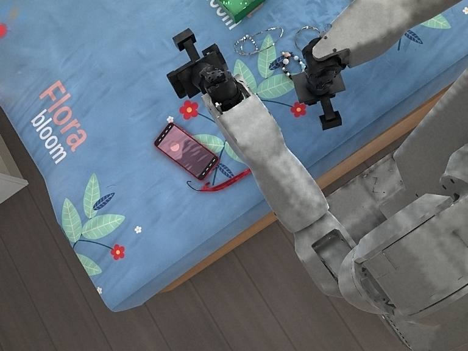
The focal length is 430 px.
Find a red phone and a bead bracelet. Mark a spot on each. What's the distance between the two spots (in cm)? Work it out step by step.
Red phone: pixel (178, 147), depth ≈ 108.1 cm
Bead bracelet: pixel (303, 67), depth ≈ 106.7 cm
Gap across the image ≈ 36.5 cm
Depth gap = 108.1 - 106.7 = 1.4 cm
Straight-line distance = √(gap across the image² + depth gap²) = √(36.5² + 1.4²) = 36.5 cm
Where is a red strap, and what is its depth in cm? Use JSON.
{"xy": [212, 189], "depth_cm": 105.9}
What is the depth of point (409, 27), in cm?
79.5
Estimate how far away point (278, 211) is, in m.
0.86
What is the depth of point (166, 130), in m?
1.09
